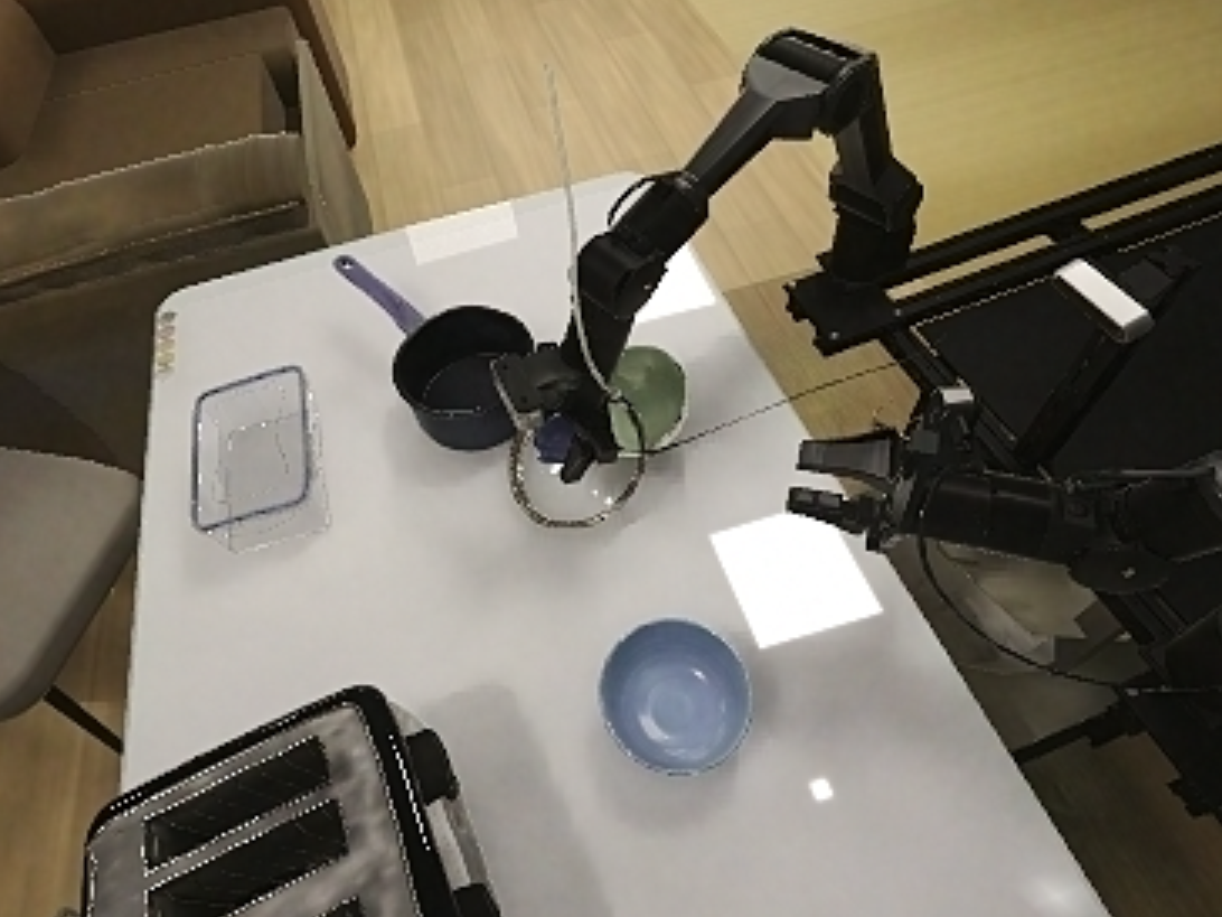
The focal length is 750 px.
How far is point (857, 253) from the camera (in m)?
0.948
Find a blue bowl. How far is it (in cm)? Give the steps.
Pixel: (656, 700)
Endpoints: (598, 696), (752, 696)
Span in the image = 752 - 598 = 154 px
Actual span: about 13.5 cm
Depth = focal length * actual span / span in the image = 750 * 13.5 / 154 = 65.7 cm
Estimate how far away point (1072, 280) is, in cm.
66.3
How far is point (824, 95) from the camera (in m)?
0.636
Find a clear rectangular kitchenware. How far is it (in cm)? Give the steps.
Pixel: (229, 455)
Endpoints: (191, 451), (322, 451)
Span in the image = 322 - 191 = 131 px
Actual span: about 14.5 cm
Depth = focal length * actual span / span in the image = 750 * 14.5 / 131 = 83.0 cm
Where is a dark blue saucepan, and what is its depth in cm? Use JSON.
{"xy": [428, 354], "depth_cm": 93.0}
